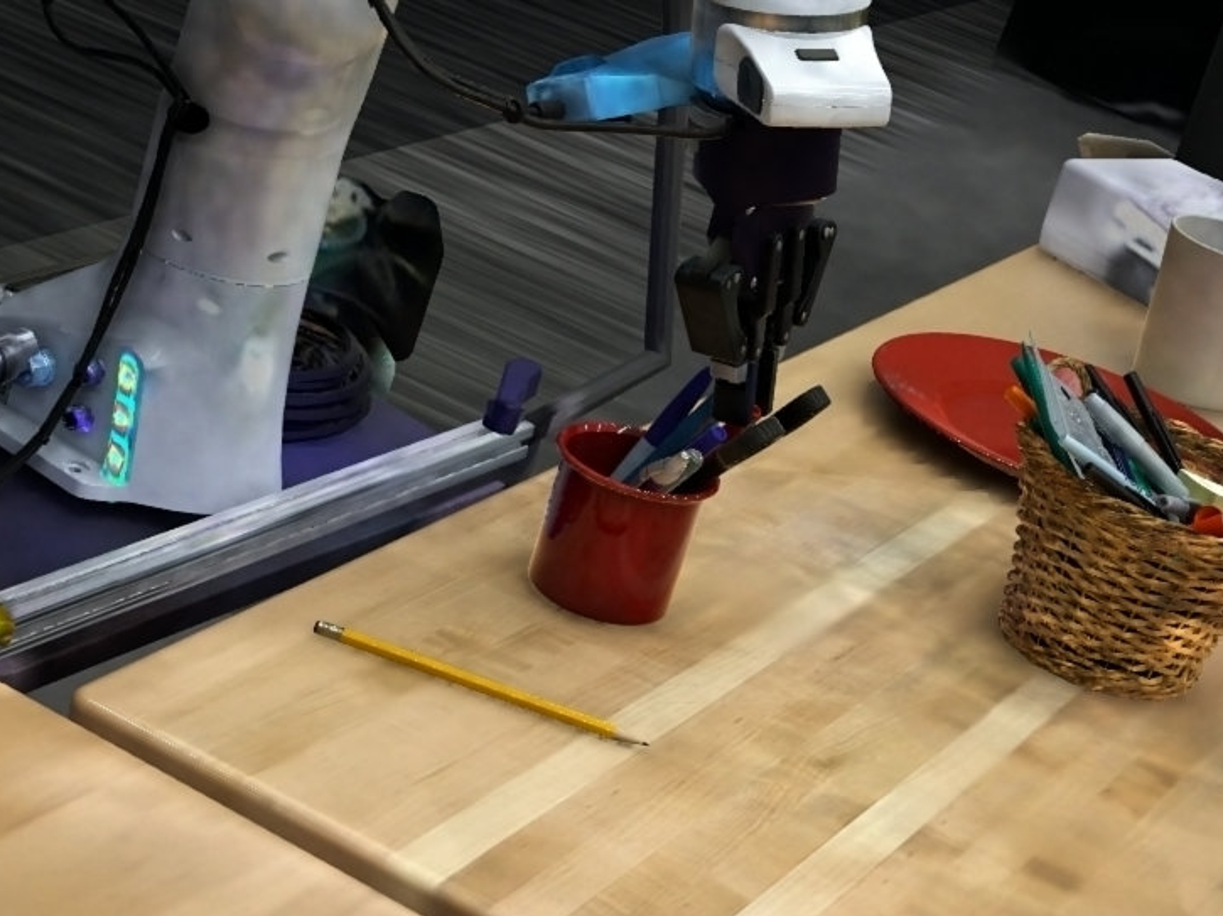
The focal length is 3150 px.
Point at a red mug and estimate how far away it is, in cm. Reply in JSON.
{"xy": [606, 554], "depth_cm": 165.6}
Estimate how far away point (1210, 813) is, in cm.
166.0
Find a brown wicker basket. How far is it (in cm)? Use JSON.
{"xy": [1112, 609], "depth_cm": 174.4}
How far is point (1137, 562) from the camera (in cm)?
172.0
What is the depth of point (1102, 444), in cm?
177.2
